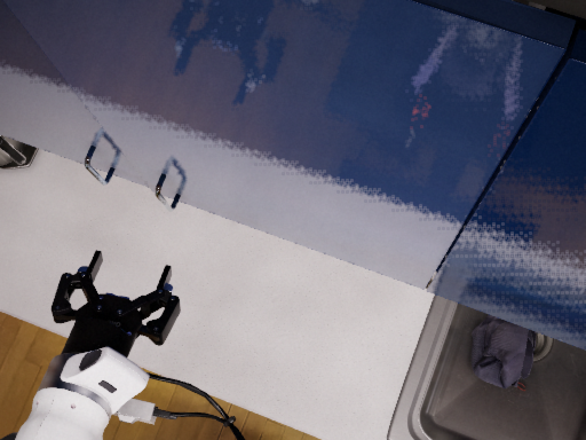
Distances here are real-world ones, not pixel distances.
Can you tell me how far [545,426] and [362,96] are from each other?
56.81 inches

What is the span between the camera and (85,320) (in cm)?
103.8

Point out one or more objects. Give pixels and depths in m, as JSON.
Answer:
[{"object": "dark cloth", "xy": [509, 358], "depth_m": 1.844}]

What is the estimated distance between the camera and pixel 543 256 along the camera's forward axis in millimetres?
869

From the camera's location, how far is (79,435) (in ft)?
3.11

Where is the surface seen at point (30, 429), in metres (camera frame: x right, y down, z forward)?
(-0.279, 0.222, 0.943)

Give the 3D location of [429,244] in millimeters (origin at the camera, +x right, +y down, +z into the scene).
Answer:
(155, 28, 1011)

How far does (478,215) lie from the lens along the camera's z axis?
32.33 inches

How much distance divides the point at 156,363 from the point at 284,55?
1.32 meters

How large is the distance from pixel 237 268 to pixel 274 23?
1328 mm

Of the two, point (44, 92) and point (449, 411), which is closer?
point (44, 92)

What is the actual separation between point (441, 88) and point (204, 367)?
4.419 feet

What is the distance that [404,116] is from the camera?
658mm

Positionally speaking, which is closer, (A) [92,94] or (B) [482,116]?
(B) [482,116]

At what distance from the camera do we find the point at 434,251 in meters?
1.03

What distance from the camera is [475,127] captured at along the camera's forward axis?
0.63 meters

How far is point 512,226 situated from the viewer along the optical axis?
0.81 metres

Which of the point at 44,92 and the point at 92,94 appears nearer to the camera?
the point at 92,94
